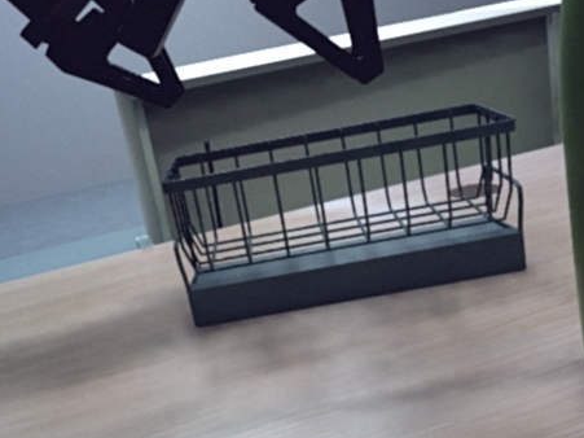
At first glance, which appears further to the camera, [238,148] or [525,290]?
[238,148]

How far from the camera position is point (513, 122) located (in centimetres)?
47.7

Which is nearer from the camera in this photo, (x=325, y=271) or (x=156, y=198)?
(x=325, y=271)

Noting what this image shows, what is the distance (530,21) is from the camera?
2108 mm

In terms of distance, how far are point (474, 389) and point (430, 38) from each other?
174.2 centimetres

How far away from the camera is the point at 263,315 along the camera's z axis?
0.499m

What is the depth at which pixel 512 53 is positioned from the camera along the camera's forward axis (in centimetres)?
211.4

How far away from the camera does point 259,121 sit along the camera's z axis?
195.2 centimetres

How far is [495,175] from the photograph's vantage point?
0.750 m

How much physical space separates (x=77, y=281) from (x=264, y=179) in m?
1.360

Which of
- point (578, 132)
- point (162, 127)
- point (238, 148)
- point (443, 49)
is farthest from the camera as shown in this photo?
point (443, 49)

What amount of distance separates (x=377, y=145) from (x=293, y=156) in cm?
153.1

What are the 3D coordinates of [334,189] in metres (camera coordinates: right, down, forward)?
(0.117, -0.080, 2.053)

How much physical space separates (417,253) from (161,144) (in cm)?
147.3

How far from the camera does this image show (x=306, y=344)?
0.448 m

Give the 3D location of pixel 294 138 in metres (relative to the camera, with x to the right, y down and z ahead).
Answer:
(0.002, -0.061, 0.560)

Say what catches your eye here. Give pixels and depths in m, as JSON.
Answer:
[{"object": "dark gray wire basket", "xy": [413, 267], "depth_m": 0.499}]

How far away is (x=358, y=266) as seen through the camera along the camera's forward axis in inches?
19.57
